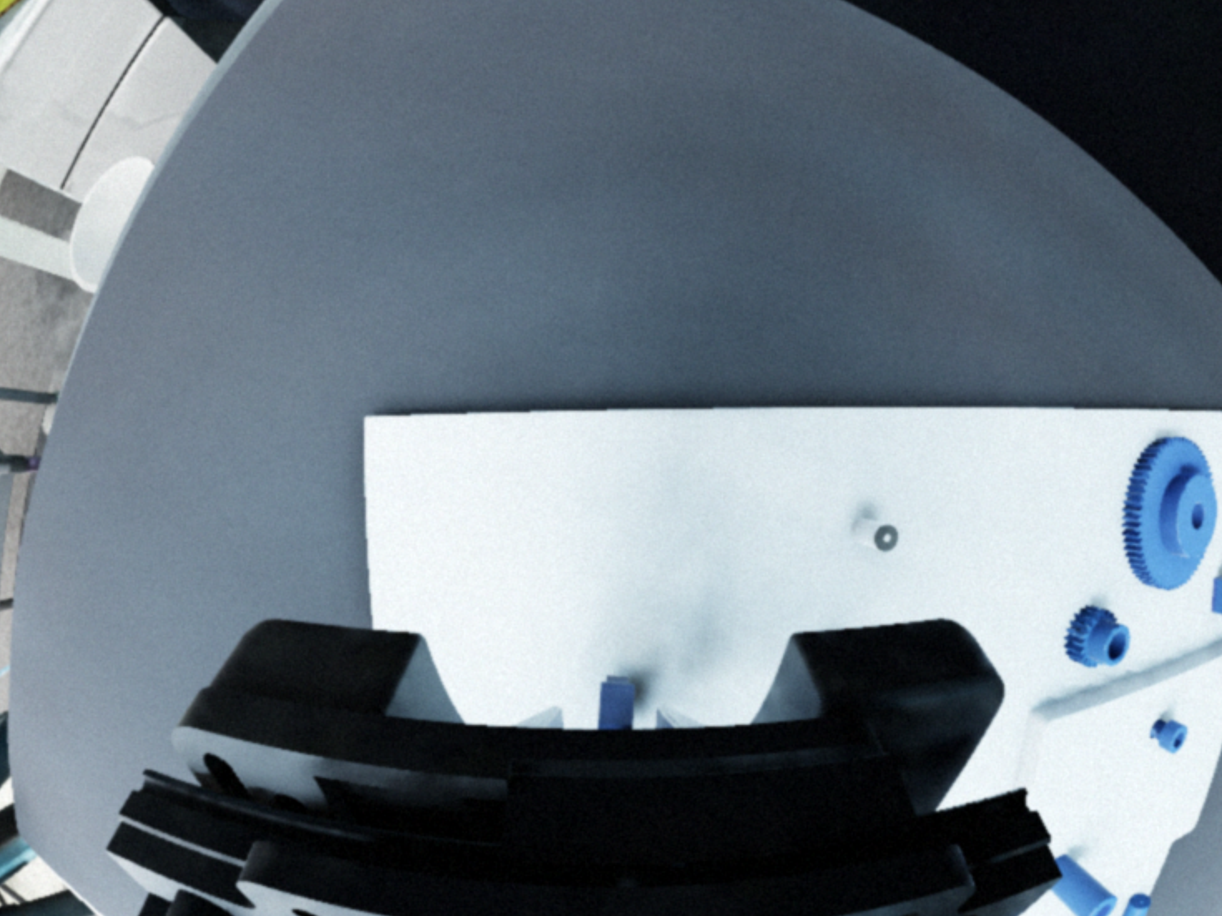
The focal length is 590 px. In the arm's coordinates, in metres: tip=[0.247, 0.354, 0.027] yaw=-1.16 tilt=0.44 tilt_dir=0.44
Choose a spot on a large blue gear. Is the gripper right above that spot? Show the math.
Large blue gear: at (1174, 497)
Where the gripper would land: (610, 693)
Error right in the image ≈ 0.216 m
Error up in the image ≈ 0.055 m
Image right, in the arm's axes = (cos(yaw), sin(yaw)) = (cos(-1.16), sin(-1.16)) = (0.399, -0.917)
Image up, in the arm's axes = (-sin(yaw), cos(yaw)) = (0.917, 0.399)
Move = error right * image right + error up * image up = 0.216 * (0.399, -0.917) + 0.055 * (0.917, 0.399) = (0.137, -0.176) m
Goal = tip + move = (0.247, 0.354) + (0.137, -0.176) = (0.384, 0.178) m
Distance to move = sqrt(0.137^2 + (-0.176)^2) = 0.223 m
Lined up (within 0.02 m)? 0.223 >= 0.02, so no
